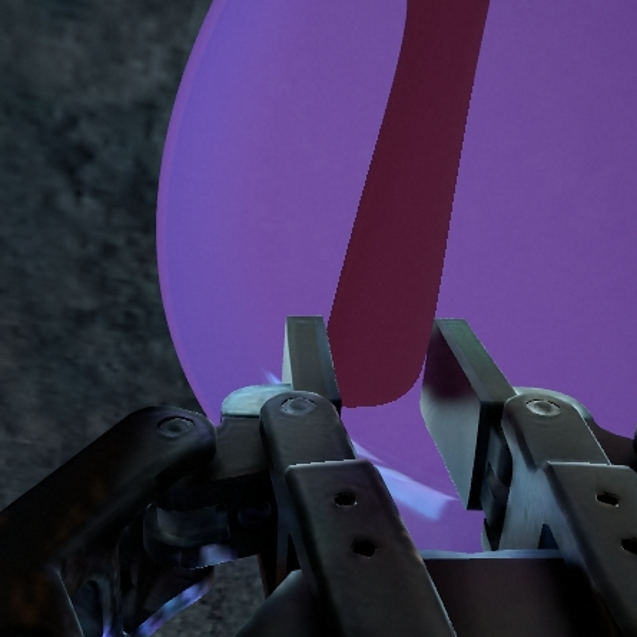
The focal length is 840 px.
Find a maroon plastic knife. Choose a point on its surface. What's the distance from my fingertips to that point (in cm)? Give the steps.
Where the fingertips would meet: at (371, 362), depth ≈ 17.2 cm
Maroon plastic knife: at (434, 98), depth ≈ 12.1 cm
Ahead = object depth - fingertip depth = 12.1 - 17.2 = -5.1 cm
Right of the fingertips ≈ 0.3 cm
Down from the fingertips ≈ -3.9 cm
Straight-line distance = sqrt(ahead^2 + right^2 + down^2) = sqrt((-5.1)^2 + 0.3^2 + (-3.9)^2) = 6.4 cm
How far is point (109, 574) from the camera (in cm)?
10.3
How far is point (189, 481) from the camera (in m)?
0.12
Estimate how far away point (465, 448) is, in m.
0.14
